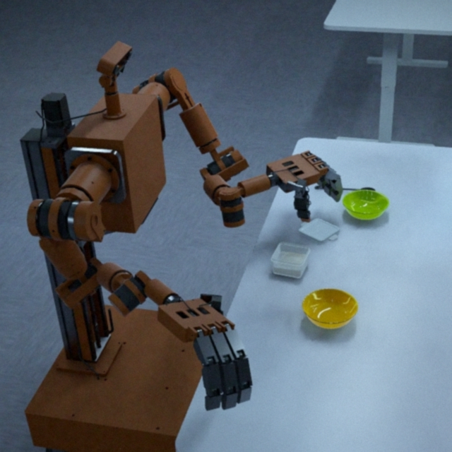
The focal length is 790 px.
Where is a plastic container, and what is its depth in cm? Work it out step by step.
Location: (283, 265)
Opposite edges: (271, 256), (307, 262)
Apparent size = √((307 - 271)² + (262 - 256)²) = 36 px
Actual size ≈ 10.9 cm
Depth = focal length · actual size / apparent size = 790 · 10.9 / 36 = 239.2 cm
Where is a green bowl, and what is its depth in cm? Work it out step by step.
Location: (366, 210)
Opposite edges: (344, 204), (388, 204)
Apparent size = 388 - 344 = 44 px
Actual size ≈ 14.2 cm
Depth = focal length · actual size / apparent size = 790 · 14.2 / 44 = 255.0 cm
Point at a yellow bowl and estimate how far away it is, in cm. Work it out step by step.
Location: (327, 302)
Opposite edges: (302, 308), (358, 308)
Apparent size = 358 - 302 = 56 px
Actual size ≈ 15.0 cm
Depth = focal length · actual size / apparent size = 790 · 15.0 / 56 = 211.6 cm
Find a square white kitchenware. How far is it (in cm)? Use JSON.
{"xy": [309, 231], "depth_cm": 252.1}
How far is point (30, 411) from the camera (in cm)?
256.8
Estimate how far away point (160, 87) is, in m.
2.50
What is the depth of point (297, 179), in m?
2.38
